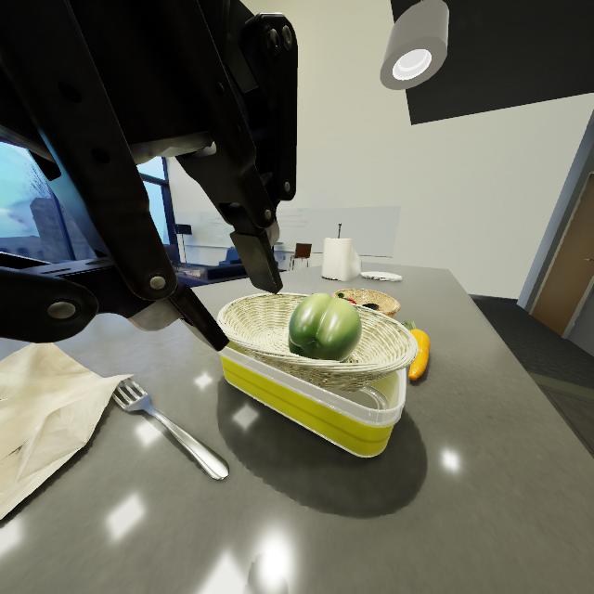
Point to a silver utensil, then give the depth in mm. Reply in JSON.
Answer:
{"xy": [216, 465], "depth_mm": 165}

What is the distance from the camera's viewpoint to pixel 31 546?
12.1 cm

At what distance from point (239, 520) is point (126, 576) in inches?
2.60

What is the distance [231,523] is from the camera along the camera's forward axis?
0.439 ft

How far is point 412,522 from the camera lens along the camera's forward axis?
0.451 ft

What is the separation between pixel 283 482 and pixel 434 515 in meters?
0.119

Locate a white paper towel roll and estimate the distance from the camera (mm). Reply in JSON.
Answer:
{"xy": [340, 261], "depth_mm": 973}

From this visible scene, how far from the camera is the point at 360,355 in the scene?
237mm

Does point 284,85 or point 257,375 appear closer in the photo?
point 284,85

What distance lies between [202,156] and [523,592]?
0.288 meters

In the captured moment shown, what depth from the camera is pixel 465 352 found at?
36.3 cm

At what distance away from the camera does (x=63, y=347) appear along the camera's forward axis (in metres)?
0.333

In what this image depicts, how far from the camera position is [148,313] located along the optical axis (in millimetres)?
60

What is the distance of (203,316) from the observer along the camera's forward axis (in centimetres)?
7.3

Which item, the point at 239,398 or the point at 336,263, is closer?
the point at 239,398

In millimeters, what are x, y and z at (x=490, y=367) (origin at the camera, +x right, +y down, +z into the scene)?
(336, 122, 320)

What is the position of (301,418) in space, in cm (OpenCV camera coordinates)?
(0.4, 13.0, 19.7)

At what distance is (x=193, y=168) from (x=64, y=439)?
0.260 metres

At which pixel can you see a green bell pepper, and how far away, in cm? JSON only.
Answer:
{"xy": [332, 319], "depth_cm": 17.6}

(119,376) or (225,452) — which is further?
(119,376)
